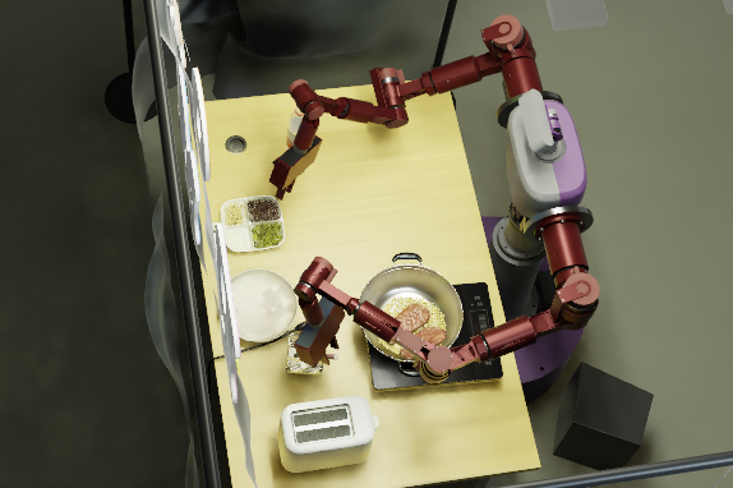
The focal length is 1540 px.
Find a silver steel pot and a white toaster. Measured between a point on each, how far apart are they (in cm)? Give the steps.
Silver steel pot: at (404, 281), depth ≈ 413.2 cm
White toaster: at (314, 447), depth ≈ 379.4 cm
Difference in the image plane ≈ 44.4 cm
Depth difference = 413.2 - 379.4 = 33.8 cm
Distance = √(difference in the image plane² + depth difference²) = √(44.4² + 33.8²) = 55.8 cm
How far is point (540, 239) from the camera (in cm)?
386.3
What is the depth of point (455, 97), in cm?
536.6
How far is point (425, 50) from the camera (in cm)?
498.0
